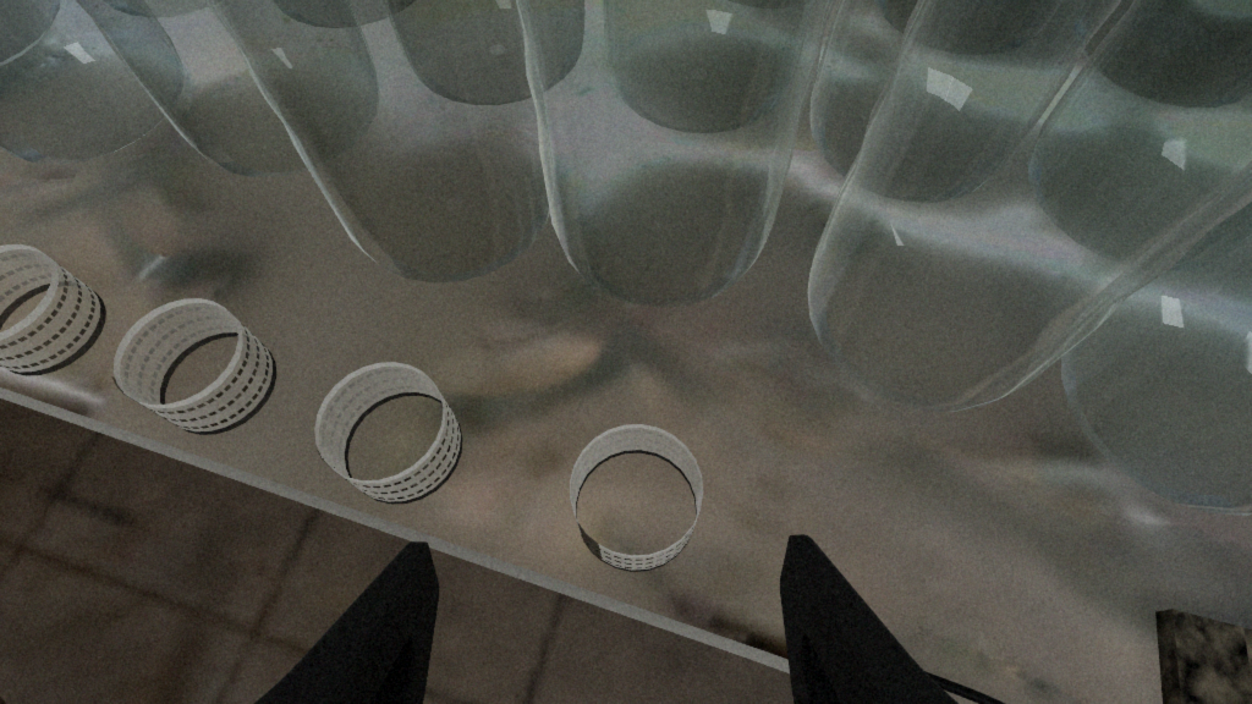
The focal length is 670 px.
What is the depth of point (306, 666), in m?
0.08
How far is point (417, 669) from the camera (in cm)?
10.8
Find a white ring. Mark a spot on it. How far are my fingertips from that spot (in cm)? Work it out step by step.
Where the fingertips would meet: pixel (607, 562), depth ~ 11.6 cm
White ring: pixel (607, 441), depth ~ 17.4 cm
Forward = object depth - fingertip depth = 17.4 - 11.6 = 5.8 cm
Right of the fingertips ~ -0.2 cm
Down from the fingertips ~ -1.3 cm
Total distance = sqrt(forward**2 + right**2 + down**2) = sqrt(5.8**2 + (-0.2)**2 + (-1.3)**2) = 5.9 cm
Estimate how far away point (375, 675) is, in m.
0.09
